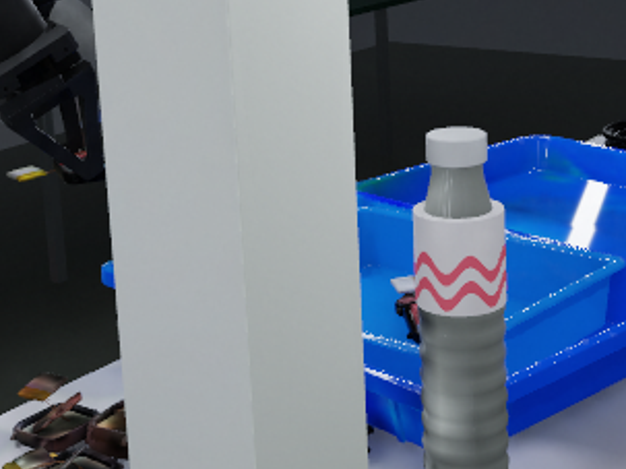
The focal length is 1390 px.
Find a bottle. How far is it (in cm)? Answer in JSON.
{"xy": [457, 304], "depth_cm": 63.4}
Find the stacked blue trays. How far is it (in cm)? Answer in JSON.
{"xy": [610, 354], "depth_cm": 78.3}
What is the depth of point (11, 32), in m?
0.888
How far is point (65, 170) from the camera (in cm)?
93.7
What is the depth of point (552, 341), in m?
0.832
